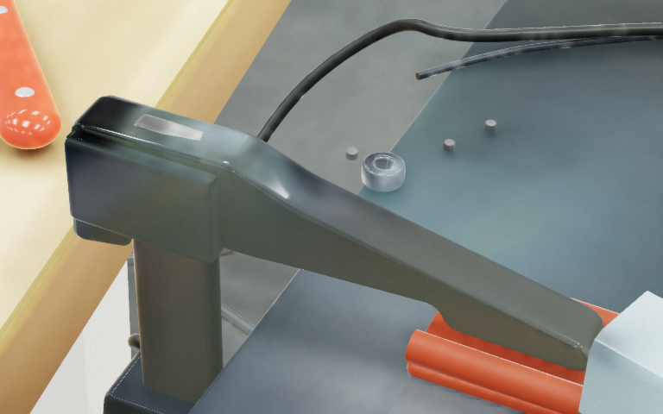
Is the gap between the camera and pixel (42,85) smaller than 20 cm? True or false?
false
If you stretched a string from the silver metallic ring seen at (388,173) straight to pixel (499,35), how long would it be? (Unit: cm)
7 cm
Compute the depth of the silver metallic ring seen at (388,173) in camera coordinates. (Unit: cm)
37 cm
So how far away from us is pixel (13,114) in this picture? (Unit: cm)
46 cm
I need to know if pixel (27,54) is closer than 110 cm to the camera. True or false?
true
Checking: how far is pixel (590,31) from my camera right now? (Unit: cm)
43 cm
